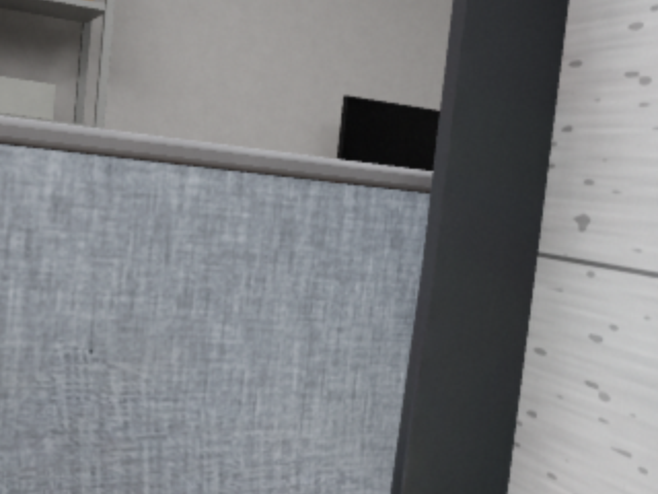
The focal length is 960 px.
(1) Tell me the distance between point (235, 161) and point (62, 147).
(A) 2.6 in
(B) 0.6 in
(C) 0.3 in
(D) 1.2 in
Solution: (A) 2.6 in
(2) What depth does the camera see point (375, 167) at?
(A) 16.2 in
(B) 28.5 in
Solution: (A) 16.2 in
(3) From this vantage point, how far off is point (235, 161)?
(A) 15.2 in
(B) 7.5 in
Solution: (A) 15.2 in
